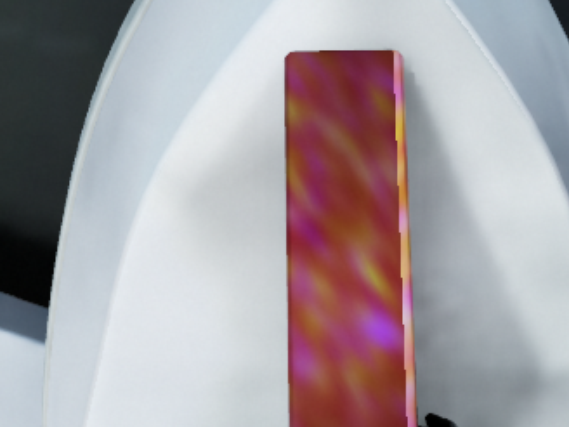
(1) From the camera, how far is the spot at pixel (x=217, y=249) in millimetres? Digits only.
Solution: 127
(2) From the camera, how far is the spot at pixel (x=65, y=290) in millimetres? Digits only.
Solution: 150
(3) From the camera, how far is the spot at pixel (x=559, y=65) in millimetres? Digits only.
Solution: 130
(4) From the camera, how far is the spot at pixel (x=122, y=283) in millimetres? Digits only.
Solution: 129
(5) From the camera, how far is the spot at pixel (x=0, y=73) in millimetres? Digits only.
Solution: 206
